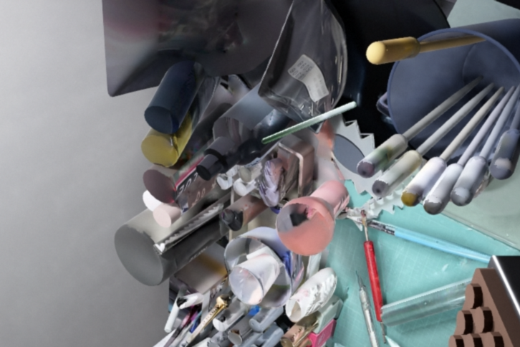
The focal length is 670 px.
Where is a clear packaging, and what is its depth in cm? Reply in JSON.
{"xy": [317, 77], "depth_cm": 53.2}
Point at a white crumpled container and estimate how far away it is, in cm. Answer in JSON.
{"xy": [306, 305], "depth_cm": 65.1}
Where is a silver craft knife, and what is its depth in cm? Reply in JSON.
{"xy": [372, 333], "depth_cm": 68.2}
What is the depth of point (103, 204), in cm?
75.1
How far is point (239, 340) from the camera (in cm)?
70.8
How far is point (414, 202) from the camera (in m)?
0.408
